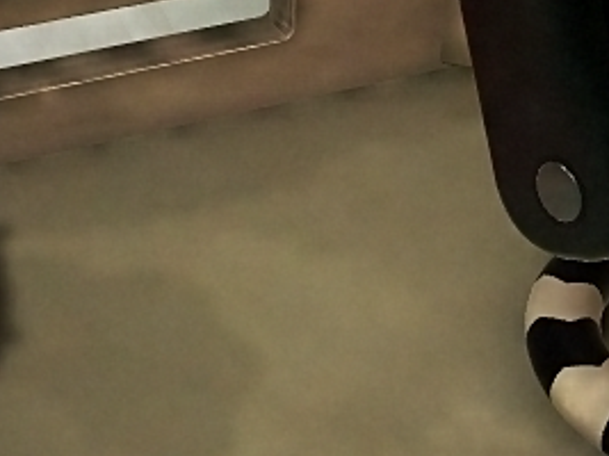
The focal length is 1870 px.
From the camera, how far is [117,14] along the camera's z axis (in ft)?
1.07

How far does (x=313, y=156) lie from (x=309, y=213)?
16 mm

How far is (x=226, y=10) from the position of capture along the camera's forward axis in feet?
1.08

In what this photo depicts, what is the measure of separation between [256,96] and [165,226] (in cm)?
3.6

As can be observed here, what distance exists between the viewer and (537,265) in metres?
0.26

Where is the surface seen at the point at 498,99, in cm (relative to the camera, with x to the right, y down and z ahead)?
(1.5, -1.0, 14.0)

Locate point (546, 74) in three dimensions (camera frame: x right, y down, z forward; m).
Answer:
(0.017, -0.011, 0.135)

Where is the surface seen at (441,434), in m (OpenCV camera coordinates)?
(0.017, 0.025, 0.228)

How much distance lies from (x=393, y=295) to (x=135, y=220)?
0.130ft

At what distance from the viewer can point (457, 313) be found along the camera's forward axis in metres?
0.25

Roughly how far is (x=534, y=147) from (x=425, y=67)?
16.6 centimetres

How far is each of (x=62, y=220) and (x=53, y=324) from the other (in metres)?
0.03

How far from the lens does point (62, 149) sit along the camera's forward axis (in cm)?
28.0

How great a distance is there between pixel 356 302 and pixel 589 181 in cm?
11.7

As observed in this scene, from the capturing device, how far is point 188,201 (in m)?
0.27

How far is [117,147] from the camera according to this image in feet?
0.92

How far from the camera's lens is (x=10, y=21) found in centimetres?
26.4

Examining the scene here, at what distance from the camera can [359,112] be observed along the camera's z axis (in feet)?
0.96
